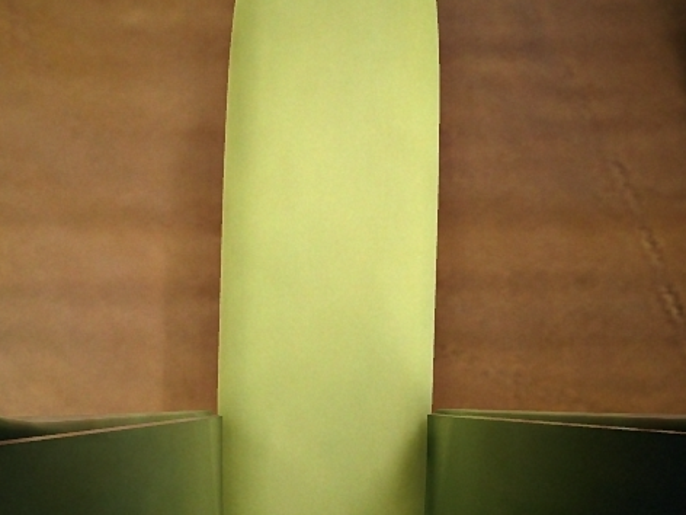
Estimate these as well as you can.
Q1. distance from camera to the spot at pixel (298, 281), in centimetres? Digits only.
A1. 8.9

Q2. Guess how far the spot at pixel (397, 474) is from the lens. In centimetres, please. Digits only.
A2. 9.0

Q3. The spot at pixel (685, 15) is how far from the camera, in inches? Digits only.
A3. 5.2

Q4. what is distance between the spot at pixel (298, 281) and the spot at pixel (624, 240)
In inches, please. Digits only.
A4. 2.3

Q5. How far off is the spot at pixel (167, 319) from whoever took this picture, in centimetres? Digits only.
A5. 12.6

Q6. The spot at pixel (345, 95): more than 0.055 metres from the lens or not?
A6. Yes

